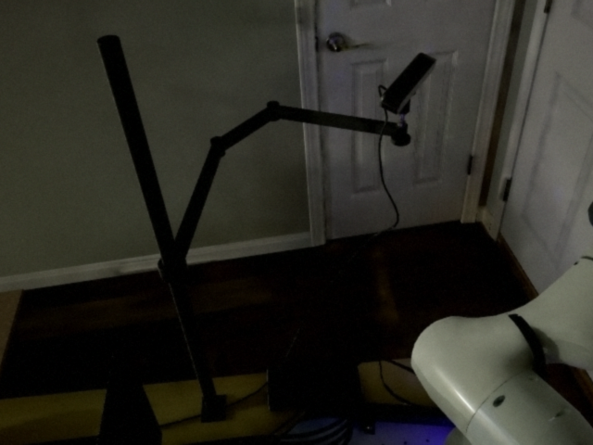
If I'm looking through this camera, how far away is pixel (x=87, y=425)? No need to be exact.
~4 feet.
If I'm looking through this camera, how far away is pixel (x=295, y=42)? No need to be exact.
~6 feet.
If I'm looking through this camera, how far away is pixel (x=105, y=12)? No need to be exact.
~6 feet.
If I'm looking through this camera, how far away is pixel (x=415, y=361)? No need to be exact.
~2 feet.
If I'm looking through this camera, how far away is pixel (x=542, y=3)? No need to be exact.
~6 feet.
